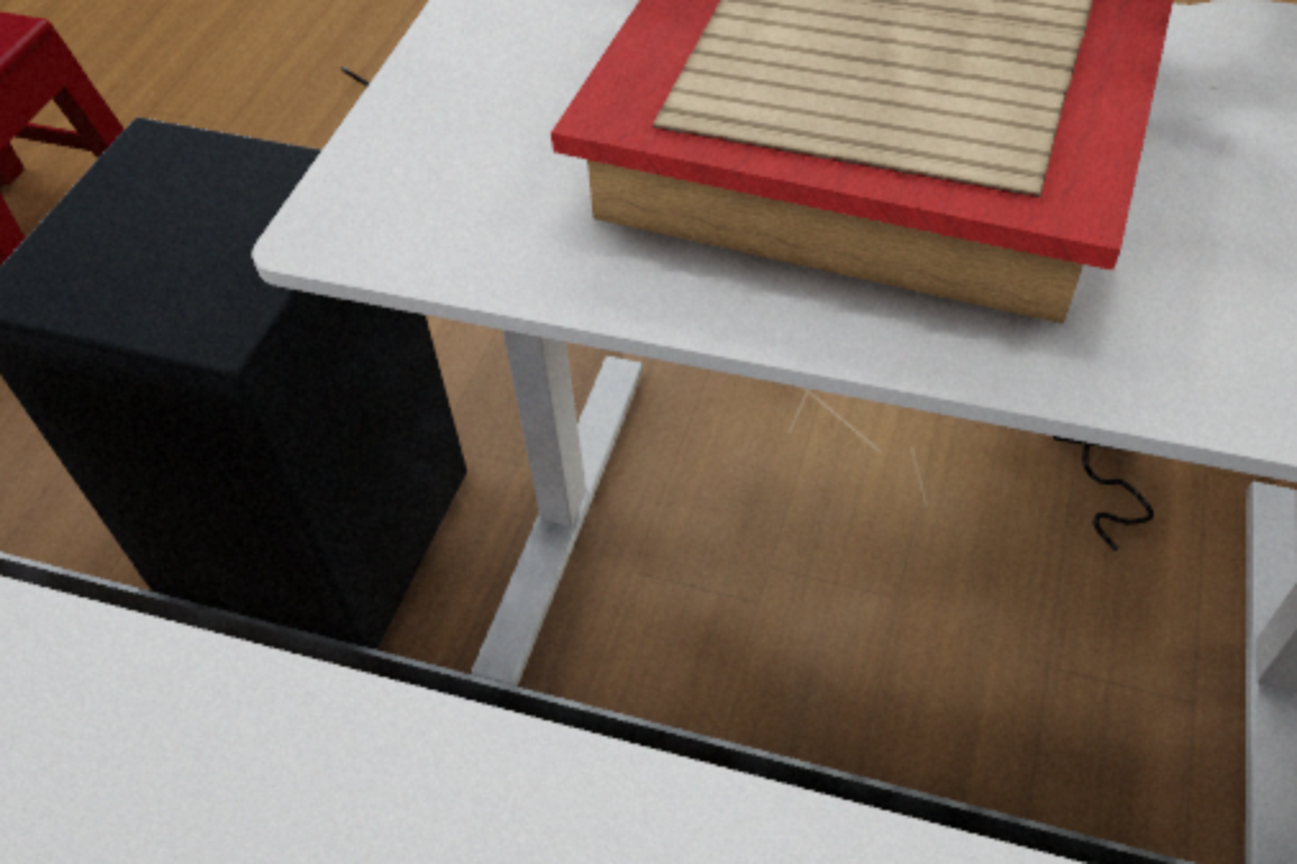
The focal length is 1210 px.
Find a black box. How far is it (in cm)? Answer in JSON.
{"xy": [321, 498], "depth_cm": 140.6}
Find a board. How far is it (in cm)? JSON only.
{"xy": [1111, 91], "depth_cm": 97.1}
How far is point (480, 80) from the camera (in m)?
1.193
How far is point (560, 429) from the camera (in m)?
1.578
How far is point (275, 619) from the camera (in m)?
1.624
